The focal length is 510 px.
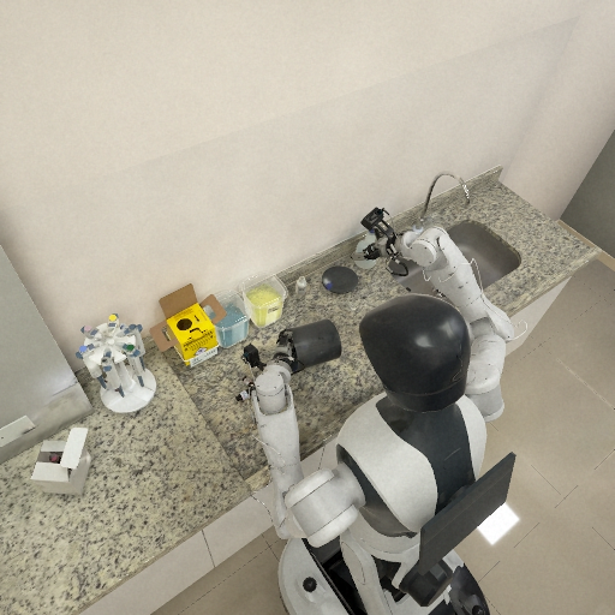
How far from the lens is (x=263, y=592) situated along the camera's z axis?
2.043 metres

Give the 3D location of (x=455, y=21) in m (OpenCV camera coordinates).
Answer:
(0.435, -0.840, 1.497)

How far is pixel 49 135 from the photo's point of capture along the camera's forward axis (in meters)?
1.011

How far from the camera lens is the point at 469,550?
7.204 ft

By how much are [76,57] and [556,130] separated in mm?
2256

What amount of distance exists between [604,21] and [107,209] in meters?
2.048

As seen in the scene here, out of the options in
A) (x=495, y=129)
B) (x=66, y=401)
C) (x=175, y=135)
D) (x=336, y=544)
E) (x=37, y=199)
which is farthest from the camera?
(x=495, y=129)

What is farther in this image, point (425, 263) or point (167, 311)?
point (167, 311)

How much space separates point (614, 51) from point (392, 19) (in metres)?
1.495

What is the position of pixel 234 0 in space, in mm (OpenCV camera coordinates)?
(-150, -632, 1051)

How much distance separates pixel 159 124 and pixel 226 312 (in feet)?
2.029

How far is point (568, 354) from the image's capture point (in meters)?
2.869

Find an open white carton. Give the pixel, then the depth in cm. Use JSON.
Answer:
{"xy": [70, 458], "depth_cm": 122.5}

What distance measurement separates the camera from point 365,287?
1.923m

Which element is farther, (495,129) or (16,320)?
(495,129)

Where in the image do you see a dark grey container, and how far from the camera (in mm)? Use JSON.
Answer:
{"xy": [323, 341], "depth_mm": 1589}

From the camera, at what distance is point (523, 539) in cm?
223.9

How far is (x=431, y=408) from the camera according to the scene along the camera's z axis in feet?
3.043

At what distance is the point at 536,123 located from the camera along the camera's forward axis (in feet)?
7.451
